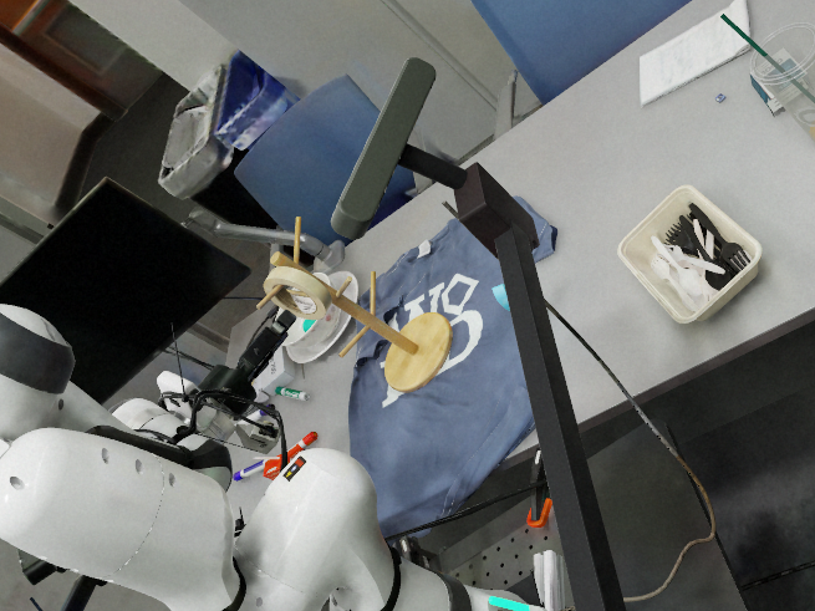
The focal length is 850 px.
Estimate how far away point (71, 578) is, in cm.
212.5
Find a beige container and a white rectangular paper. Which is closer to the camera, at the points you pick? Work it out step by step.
Beige container: pixel (671, 208), depth: about 129.9 cm
White rectangular paper: pixel (676, 60), depth: about 152.3 cm
Comparison: 129.9 < 152.3
Closer to the camera: beige container
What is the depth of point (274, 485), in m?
0.850
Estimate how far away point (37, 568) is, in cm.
113.3
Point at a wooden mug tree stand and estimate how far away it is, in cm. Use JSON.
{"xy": [417, 344], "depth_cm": 159.0}
